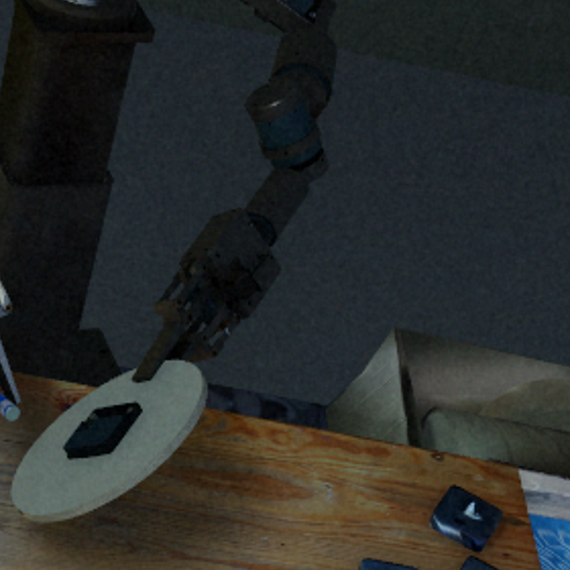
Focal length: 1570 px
From the camera, how far is the spot at x=243, y=235 (metres)? Round it.
1.6
How much distance separates the camera from the spot at x=302, y=192 (metres)? Round it.
1.7
Work out how far the spot at x=528, y=391 is from the camera's viewpoint. Answer in metres. Round it.
2.1
From the camera's point of view, is the spot at x=55, y=88 more than 4.2 metres away? (Y/N)
N
What's the distance to the spot at x=263, y=121 from the camera position (metres)? Round it.
1.7
Checking: how far is the spot at x=302, y=192 from the spot at x=243, y=235 (metres)? Round it.
0.1
